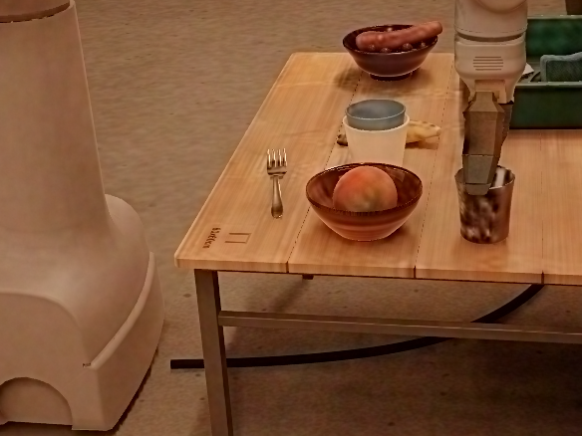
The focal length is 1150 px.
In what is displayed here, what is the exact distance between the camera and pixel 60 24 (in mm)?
1662

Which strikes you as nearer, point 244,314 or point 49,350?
point 244,314

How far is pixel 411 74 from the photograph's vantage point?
1962mm

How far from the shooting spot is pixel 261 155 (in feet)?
5.542

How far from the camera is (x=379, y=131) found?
1.511 m

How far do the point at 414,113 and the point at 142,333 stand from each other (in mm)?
578

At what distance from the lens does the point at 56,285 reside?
5.706ft

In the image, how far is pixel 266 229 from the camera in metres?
1.474

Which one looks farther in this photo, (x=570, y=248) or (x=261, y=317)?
(x=261, y=317)

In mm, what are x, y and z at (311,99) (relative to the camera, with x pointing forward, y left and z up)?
(1889, -34, 196)

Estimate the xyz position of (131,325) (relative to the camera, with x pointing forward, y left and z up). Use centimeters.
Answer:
(185.7, 25.9, -17.4)

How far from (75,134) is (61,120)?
3.6 cm

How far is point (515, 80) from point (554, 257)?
0.221 metres

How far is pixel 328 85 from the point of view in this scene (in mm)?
1944

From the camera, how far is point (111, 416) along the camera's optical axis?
5.912 ft

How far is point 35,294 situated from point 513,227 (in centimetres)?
72.5

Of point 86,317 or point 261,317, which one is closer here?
point 261,317
